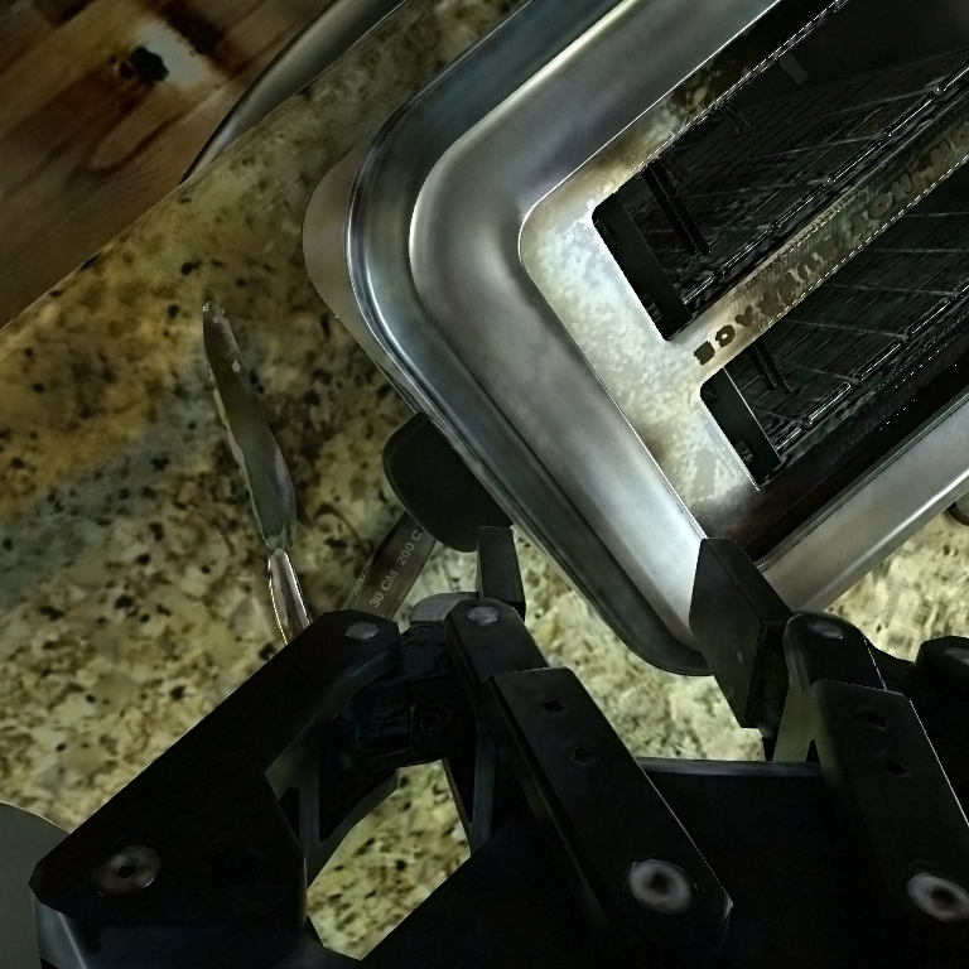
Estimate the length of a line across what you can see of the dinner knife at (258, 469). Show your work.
Actual size ≈ 2.1 cm
Edge pixels: (239, 475), (284, 462)
Size in the image = √((284 - 239)² + (475 - 462)²) = 47 px
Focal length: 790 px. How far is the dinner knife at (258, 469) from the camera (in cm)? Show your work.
Depth = focal length × actual size / size in the image = 790 × 2.1 / 47 = 35.3 cm
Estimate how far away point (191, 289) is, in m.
0.341
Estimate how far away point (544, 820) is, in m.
0.080
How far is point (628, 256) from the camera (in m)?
0.207
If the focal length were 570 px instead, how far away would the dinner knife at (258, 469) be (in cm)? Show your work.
Depth = focal length × actual size / size in the image = 570 × 2.1 / 47 = 25.5 cm
